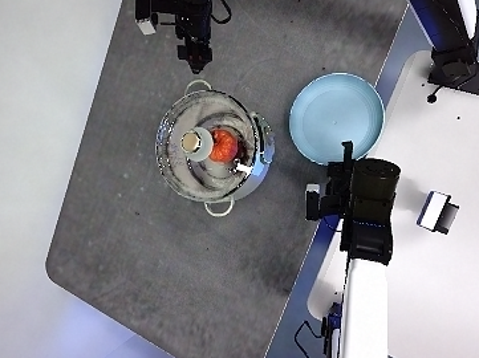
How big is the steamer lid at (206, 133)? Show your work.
Physical span ~ 23.5 cm
Edge pixels: (206, 90), (206, 201)
Span in pixels = 201 - 90 = 111 px
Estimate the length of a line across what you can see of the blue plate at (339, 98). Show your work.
Physical span ~ 19.8 cm
Edge pixels: (289, 126), (383, 110)
Span in pixels = sqrt((383 - 289)**2 + (126 - 110)**2) = 95 px
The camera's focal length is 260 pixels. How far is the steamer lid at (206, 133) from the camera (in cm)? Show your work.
Depth = focal length * physical span / span in pixels = 260 * 23.5 / 111 = 55.0 cm
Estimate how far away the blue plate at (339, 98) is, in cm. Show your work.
Depth = focal length * physical span / span in pixels = 260 * 19.8 / 95 = 54.2 cm
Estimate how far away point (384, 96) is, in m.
1.283
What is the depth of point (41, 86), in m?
0.665
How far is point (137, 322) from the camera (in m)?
0.768
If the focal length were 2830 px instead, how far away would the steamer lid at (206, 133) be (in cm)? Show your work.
Depth = focal length * physical span / span in pixels = 2830 * 23.5 / 111 = 599.1 cm
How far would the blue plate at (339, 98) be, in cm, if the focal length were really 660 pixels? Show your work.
Depth = focal length * physical span / span in pixels = 660 * 19.8 / 95 = 137.6 cm
